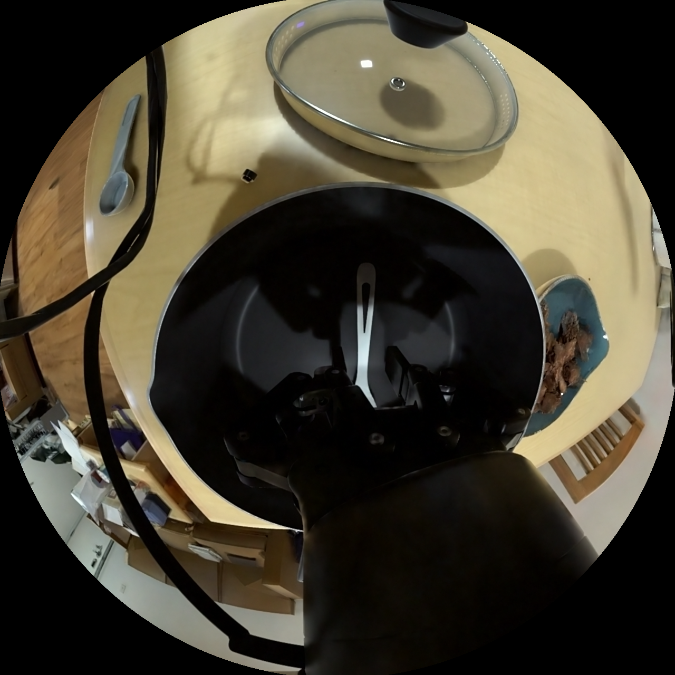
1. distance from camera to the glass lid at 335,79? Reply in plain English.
The depth of the glass lid at 335,79 is 0.080 metres.
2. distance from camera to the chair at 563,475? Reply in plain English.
The depth of the chair at 563,475 is 0.343 metres.
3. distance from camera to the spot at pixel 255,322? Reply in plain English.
The depth of the spot at pixel 255,322 is 0.166 metres.
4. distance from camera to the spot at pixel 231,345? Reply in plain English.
The depth of the spot at pixel 231,345 is 0.168 metres.
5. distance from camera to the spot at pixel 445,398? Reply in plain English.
The depth of the spot at pixel 445,398 is 0.123 metres.
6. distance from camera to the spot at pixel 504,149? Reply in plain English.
The depth of the spot at pixel 504,149 is 0.124 metres.
